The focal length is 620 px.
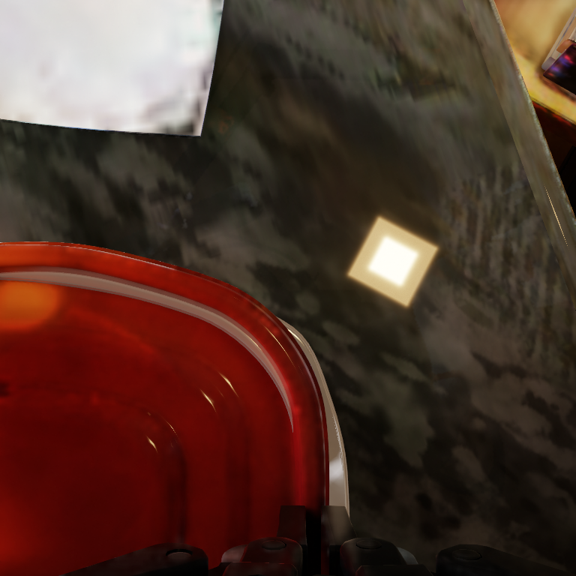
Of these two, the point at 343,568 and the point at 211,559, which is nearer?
the point at 343,568

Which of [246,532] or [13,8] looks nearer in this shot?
[246,532]

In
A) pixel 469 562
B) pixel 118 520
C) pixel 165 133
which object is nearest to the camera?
pixel 469 562

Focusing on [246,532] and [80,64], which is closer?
[246,532]

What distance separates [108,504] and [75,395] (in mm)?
31

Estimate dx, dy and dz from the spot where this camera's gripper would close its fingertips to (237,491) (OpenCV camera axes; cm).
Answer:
(-2.1, -1.2, 0.7)

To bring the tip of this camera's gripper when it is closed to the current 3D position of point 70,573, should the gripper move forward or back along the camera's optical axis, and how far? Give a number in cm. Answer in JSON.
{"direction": "back", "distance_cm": 6.0}

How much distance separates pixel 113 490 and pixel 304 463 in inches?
2.07

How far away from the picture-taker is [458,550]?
121mm

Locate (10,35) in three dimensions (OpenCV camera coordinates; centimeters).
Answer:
(-12.2, -11.1, 27.5)

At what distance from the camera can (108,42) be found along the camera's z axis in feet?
0.901

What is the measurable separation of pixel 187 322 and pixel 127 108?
0.438 ft

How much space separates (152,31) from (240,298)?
16.2 cm

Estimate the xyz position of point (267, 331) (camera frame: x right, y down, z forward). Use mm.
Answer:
(-6, 12, 171)

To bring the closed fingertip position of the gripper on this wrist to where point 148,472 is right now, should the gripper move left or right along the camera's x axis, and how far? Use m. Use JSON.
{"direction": "left", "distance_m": 0.045}

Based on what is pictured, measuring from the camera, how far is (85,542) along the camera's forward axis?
0.552 feet

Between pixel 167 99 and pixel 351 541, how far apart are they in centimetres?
20.8

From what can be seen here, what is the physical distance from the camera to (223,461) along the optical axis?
17.5cm

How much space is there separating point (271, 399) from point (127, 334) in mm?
46

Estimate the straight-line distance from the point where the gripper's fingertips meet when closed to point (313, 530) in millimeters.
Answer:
5

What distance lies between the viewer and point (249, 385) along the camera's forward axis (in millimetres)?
179

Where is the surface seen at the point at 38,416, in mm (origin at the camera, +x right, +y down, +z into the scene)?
(-69, 35, 171)

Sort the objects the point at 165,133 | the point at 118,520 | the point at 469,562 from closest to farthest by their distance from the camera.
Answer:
the point at 469,562 → the point at 118,520 → the point at 165,133

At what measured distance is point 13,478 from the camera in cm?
17.0

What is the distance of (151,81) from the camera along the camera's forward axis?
27.3 cm

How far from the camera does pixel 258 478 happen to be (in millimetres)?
177

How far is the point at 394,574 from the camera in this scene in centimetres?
9.8
